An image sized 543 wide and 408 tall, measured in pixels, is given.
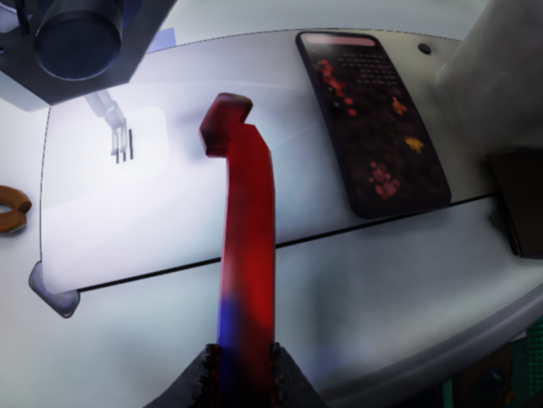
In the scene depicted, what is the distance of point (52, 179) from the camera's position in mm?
167

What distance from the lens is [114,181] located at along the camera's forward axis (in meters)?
0.169

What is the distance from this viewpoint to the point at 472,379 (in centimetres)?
42.3

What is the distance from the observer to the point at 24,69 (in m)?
0.072

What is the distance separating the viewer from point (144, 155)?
0.581 ft

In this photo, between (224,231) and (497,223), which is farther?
(497,223)

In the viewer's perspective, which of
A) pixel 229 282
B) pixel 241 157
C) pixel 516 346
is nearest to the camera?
pixel 229 282

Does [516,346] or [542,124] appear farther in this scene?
[516,346]

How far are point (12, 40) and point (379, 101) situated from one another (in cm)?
20.8

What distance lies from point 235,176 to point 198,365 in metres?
0.073

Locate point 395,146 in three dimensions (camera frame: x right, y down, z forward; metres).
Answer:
(0.081, -0.039, 0.184)

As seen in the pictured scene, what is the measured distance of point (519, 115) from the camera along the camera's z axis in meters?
0.156

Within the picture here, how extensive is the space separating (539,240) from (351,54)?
0.204m

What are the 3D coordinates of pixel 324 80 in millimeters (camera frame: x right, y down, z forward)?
(38, -88, 200)

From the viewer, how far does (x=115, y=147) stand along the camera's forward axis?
6.57 inches

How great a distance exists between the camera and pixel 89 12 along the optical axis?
0.124 ft
